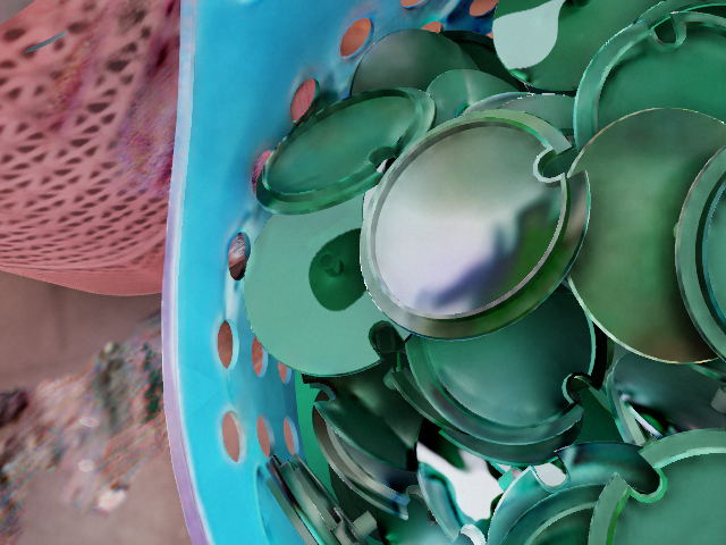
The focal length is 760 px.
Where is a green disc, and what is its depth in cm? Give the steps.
Location: (344, 153)
Endpoints: (258, 201), (432, 97)
Span in pixels = sqrt((432 - 258)^2 + (201 - 97)^2) = 203 px
Actual span ≈ 7.7 cm
Depth = focal length * actual span / span in pixels = 760 * 7.7 / 203 = 28.8 cm
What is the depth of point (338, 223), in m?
0.277
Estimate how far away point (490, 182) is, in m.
0.235
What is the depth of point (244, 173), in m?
0.301
